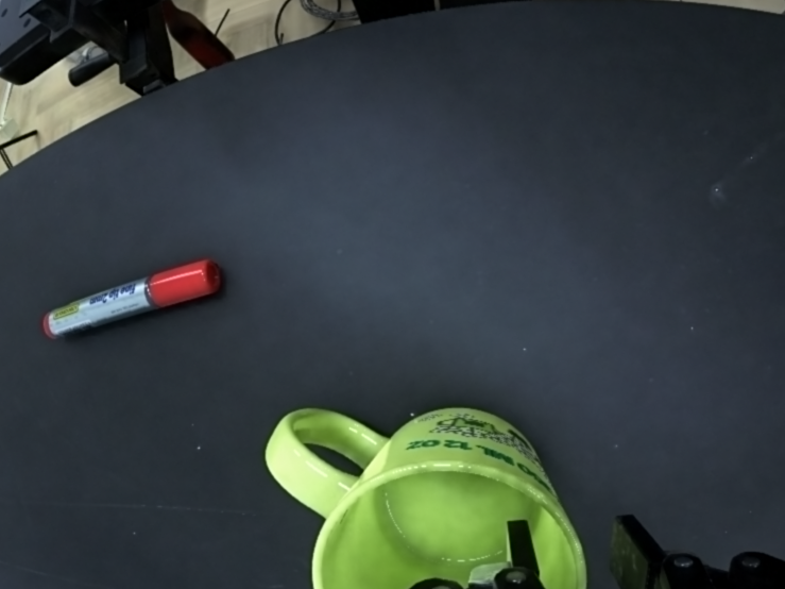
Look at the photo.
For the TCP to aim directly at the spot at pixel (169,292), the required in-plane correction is 7.3 inches to the left and 3.6 inches up.
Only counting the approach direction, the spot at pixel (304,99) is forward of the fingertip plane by 2.9 inches.
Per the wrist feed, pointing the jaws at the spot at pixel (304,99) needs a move up.
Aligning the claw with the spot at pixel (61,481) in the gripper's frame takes 12.1 inches to the left and 1.0 inches down.
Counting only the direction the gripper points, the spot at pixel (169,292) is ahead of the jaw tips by 2.2 inches.
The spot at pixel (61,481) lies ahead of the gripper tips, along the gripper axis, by 2.9 inches.
